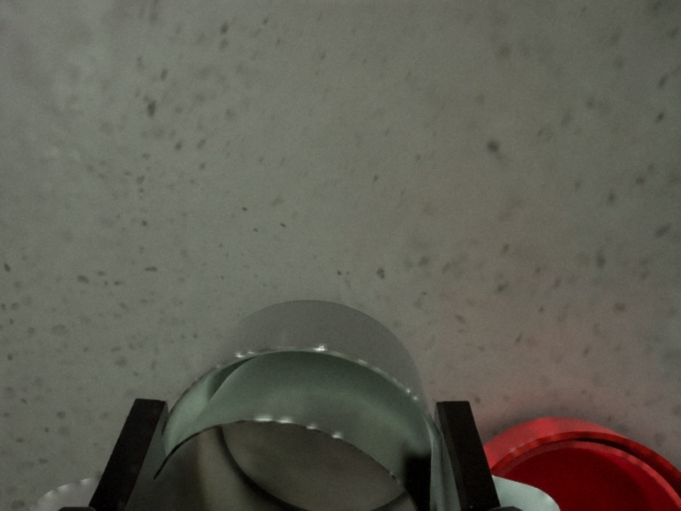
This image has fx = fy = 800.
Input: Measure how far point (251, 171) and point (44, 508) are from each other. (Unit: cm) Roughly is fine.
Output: About 15cm apart.
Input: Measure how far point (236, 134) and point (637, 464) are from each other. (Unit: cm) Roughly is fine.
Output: About 16cm apart.
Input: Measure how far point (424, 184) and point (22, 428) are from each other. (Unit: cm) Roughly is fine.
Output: About 16cm apart.
